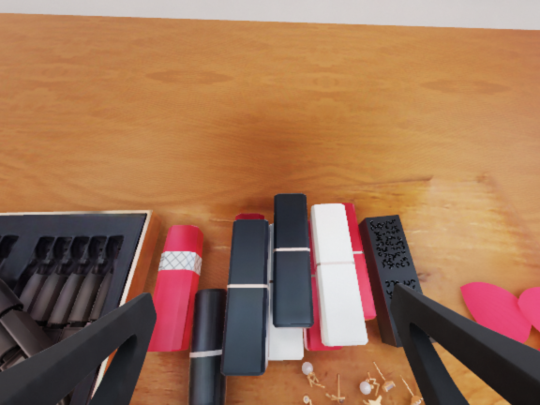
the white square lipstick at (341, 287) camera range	5.0 in.
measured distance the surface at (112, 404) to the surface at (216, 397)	2.5 in.
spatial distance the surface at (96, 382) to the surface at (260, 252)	4.2 in.
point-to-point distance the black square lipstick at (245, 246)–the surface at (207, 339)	2.2 in.
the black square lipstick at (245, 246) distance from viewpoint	5.4 in.
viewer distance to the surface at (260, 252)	5.3 in.
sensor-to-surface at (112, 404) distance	3.2 in.
